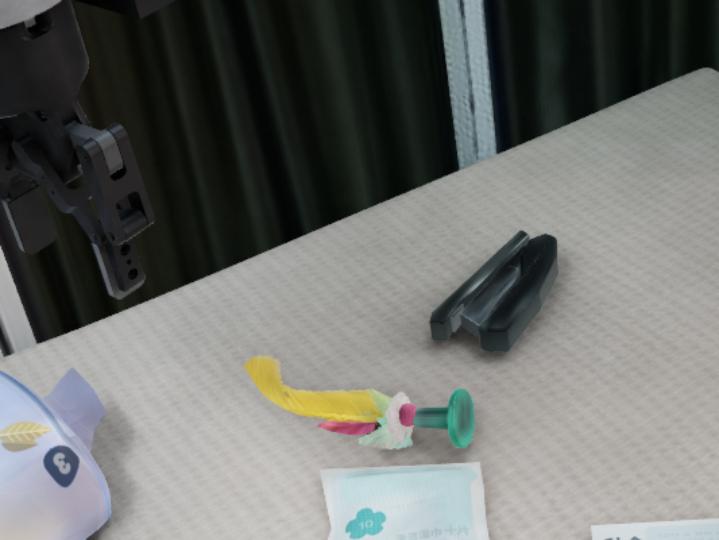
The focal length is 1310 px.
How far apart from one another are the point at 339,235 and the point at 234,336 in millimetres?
137

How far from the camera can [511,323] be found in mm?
872

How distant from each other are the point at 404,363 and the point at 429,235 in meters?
0.154

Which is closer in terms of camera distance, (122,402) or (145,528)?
(145,528)

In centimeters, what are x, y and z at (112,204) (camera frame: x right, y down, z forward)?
(-12.4, -3.3, 65.9)

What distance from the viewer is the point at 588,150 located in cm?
107.6

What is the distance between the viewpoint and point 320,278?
3.232ft

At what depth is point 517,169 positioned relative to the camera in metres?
1.069

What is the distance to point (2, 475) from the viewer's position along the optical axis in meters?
0.746

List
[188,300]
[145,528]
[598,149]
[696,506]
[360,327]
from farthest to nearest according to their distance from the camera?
[598,149], [188,300], [360,327], [145,528], [696,506]

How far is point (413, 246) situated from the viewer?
100.1 cm

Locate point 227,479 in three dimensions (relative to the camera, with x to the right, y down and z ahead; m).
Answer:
(-0.083, 0.132, 0.822)

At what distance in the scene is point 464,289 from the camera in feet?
2.999

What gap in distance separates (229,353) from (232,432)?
0.279ft

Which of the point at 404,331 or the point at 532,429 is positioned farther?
the point at 404,331

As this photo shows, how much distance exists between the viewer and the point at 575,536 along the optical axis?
2.427 feet

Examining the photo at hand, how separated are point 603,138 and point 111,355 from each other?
1.454 feet
